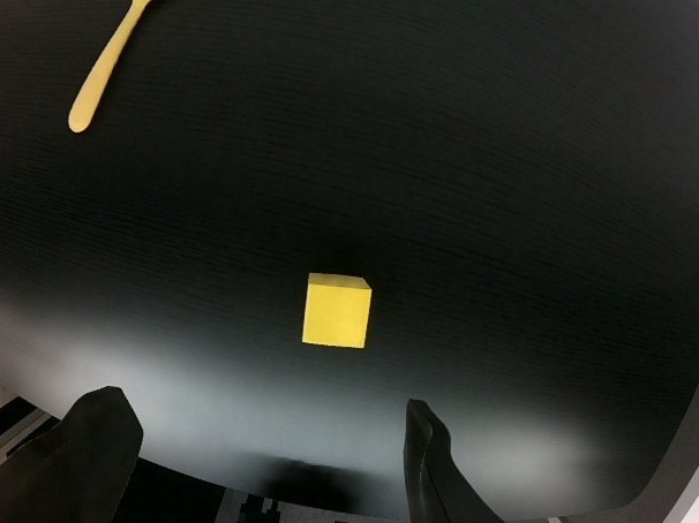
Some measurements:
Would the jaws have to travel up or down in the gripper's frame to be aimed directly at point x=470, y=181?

up

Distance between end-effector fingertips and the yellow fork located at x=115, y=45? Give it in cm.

about 26.2 centimeters

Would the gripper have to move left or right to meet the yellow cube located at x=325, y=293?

right

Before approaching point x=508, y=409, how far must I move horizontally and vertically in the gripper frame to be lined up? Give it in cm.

right by 15.4 centimeters; down by 13.1 centimeters

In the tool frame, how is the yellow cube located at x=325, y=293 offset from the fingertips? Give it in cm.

right by 1.6 centimeters; down by 2.1 centimeters; forward by 11.0 centimeters

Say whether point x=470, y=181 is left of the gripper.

no

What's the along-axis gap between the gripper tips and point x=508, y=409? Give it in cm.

about 11.5 centimeters

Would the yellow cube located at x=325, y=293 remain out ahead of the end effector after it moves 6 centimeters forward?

yes

